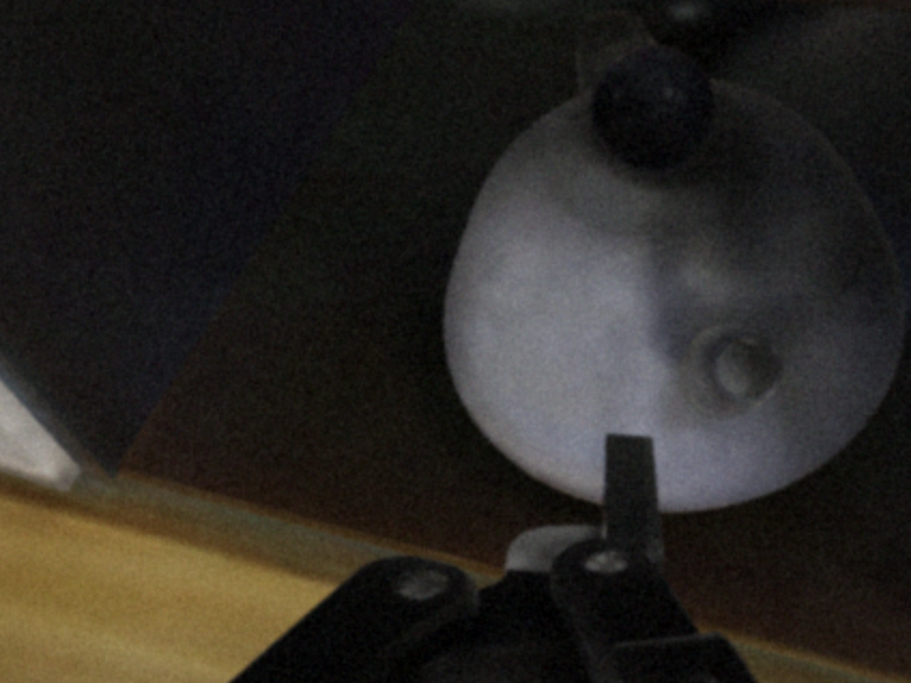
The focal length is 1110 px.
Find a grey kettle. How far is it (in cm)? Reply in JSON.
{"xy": [697, 340], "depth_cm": 26.1}
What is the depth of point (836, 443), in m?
0.291
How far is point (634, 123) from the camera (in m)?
0.258
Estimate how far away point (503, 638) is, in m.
0.115
